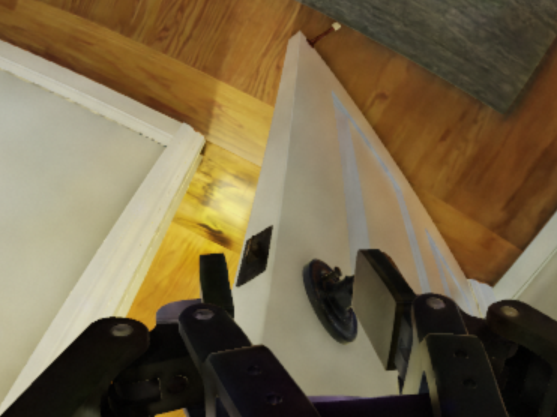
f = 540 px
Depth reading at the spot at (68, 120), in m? 1.052 meters
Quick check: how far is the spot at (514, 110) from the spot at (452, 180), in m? 0.236 meters
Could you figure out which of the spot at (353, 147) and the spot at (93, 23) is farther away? the spot at (93, 23)
